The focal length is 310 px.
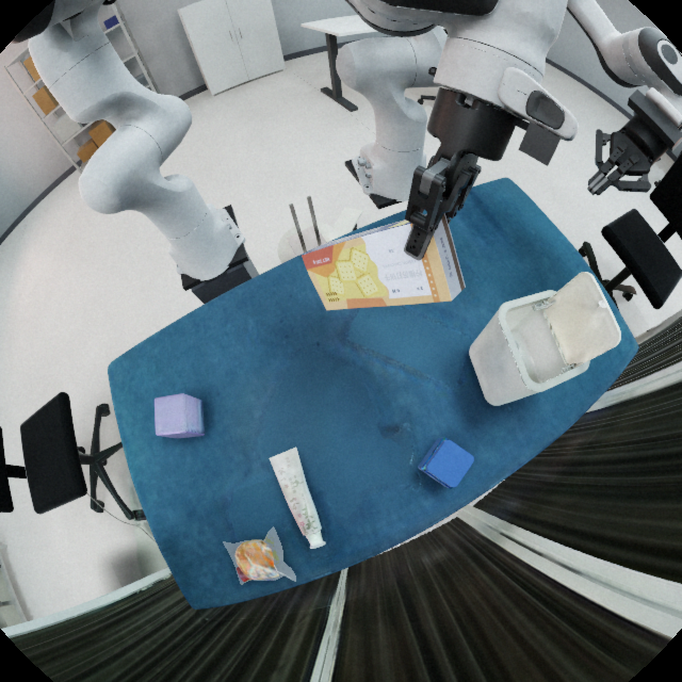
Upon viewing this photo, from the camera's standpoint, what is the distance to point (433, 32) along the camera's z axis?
31.2 cm

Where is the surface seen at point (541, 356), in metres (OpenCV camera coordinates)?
(0.375, 0.029, 0.488)

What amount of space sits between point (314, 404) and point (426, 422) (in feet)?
0.662

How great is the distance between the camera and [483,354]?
0.475 meters

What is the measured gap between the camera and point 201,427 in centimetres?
52.6

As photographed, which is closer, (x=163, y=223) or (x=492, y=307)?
(x=163, y=223)

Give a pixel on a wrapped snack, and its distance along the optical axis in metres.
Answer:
[258, 558], 0.423 metres

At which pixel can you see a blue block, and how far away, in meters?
[440, 467], 0.429 meters

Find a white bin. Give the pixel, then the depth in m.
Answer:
(549, 356), 0.466 m

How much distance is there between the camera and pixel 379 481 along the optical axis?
0.485 m

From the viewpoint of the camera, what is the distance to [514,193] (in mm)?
688

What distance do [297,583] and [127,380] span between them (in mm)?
563

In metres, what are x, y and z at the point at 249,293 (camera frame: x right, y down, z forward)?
(-0.195, -0.102, 0.634)

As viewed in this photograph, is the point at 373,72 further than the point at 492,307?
No

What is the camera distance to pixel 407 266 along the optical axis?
0.323 meters

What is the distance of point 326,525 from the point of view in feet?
1.523

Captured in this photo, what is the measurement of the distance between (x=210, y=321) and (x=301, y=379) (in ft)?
0.800

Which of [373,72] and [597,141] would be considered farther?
[373,72]

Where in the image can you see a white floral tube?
[290, 467]

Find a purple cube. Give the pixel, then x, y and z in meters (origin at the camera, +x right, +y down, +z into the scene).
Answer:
(187, 418), at (-0.270, 0.135, 0.481)

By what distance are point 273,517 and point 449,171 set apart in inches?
22.13

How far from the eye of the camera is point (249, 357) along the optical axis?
58.3 centimetres
